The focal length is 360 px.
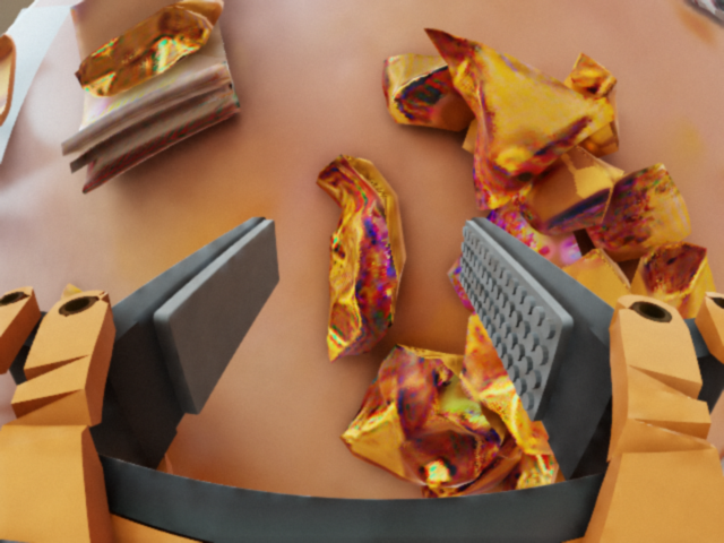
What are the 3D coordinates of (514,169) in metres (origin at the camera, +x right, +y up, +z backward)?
(0.062, 0.042, -0.135)

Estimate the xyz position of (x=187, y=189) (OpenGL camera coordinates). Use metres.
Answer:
(-0.102, 0.048, -0.190)

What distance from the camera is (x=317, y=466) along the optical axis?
195mm

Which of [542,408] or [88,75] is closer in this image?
[542,408]

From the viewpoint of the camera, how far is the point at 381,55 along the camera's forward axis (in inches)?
7.49

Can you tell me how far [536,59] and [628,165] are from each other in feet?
0.316

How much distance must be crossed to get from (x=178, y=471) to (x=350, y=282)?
17.4 cm

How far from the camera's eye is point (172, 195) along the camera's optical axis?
190mm

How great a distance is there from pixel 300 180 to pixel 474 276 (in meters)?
0.128

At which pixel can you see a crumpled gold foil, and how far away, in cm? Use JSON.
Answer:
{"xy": [364, 293], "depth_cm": 16.6}

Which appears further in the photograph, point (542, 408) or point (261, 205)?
point (261, 205)

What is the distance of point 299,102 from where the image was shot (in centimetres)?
19.0

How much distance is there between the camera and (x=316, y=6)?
0.619 ft

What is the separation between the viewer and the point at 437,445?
16.5 centimetres

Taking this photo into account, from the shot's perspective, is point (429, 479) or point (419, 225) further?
point (419, 225)

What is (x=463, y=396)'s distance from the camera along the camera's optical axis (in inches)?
6.06

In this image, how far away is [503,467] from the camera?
18.2cm

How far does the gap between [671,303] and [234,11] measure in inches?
13.10
